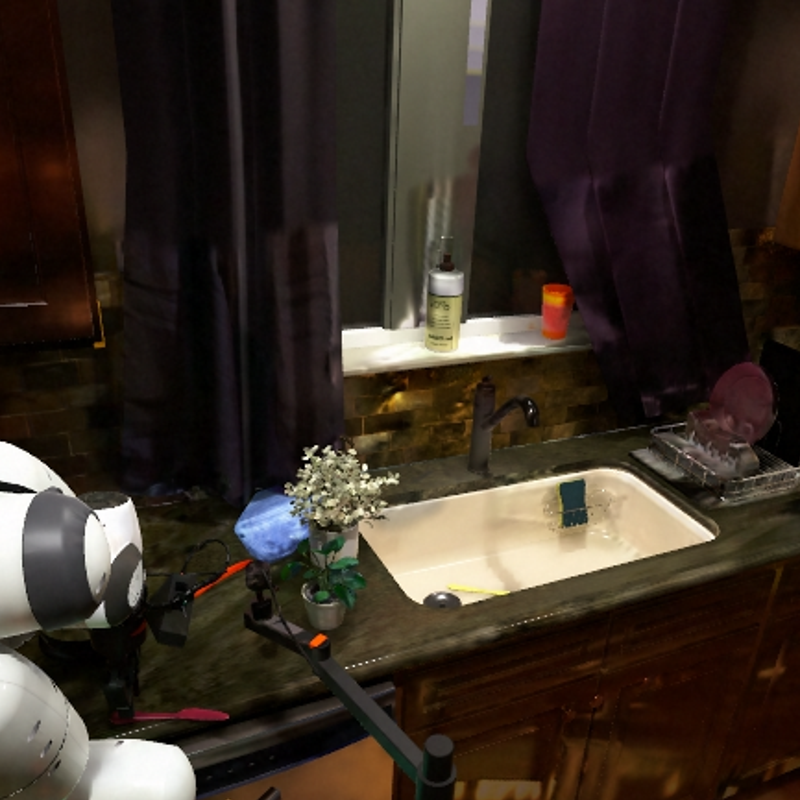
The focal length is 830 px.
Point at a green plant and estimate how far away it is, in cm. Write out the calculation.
Pixel: (331, 603)
Endpoints: (301, 594), (357, 559)
Span in pixels = √((357 − 301)² + (594 − 559)²) = 66 px
Actual span ≈ 11.4 cm
Depth = focal length × actual span ÷ span in pixels = 830 × 11.4 ÷ 66 = 143.4 cm
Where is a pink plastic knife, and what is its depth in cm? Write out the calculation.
Pixel: (193, 714)
Endpoints: (111, 717), (227, 713)
Span in pixels = √((227 − 111)² + (717 − 713)²) = 116 px
Actual span ≈ 16.5 cm
Depth = focal length × actual span ÷ span in pixels = 830 × 16.5 ÷ 116 = 118.1 cm
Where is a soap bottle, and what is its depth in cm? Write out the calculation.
Pixel: (449, 315)
Endpoints: (441, 352), (447, 253)
Span in pixels = √((447 − 441)² + (352 − 253)²) = 99 px
Actual span ≈ 22.5 cm
Depth = focal length × actual span ÷ span in pixels = 830 × 22.5 ÷ 99 = 188.6 cm
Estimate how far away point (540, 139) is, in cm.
171.9
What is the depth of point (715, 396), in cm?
215.8
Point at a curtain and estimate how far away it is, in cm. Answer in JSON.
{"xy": [642, 145], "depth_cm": 184.6}
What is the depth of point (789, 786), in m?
2.387
